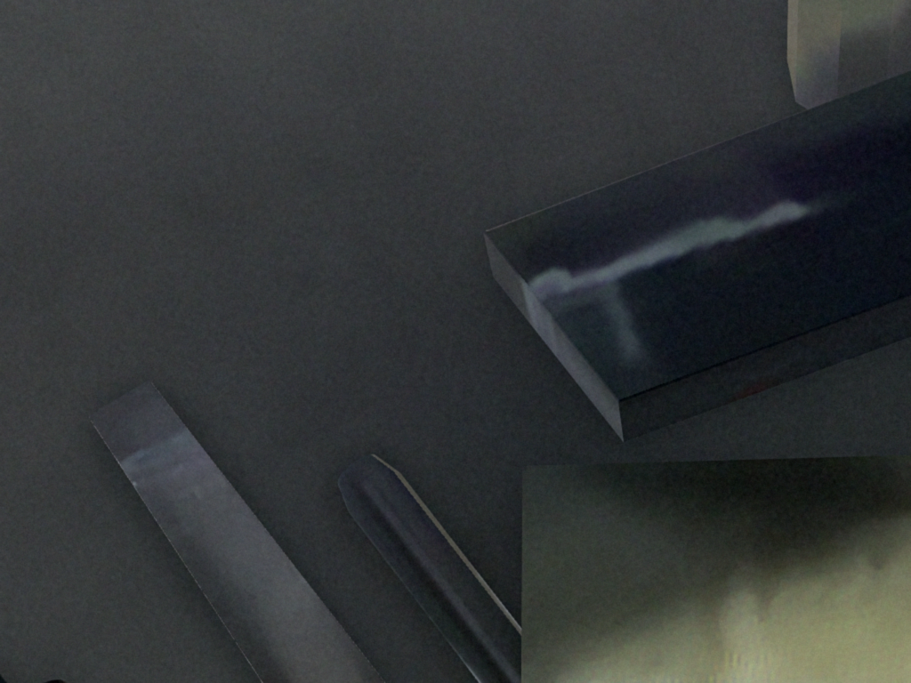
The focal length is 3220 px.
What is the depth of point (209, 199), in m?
0.572
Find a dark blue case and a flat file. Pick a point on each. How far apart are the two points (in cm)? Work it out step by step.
Dark blue case: pixel (749, 285), depth ~ 53.1 cm
Flat file: pixel (268, 606), depth ~ 53.8 cm
Offset across the image ~ 9.6 cm
Depth offset = 53.8 - 53.1 = 0.7 cm
Distance = sqrt(offset across the image**2 + depth offset**2) = sqrt(9.6**2 + 0.7**2) = 9.6 cm
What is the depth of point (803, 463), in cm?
51.3
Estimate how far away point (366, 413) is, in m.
0.556
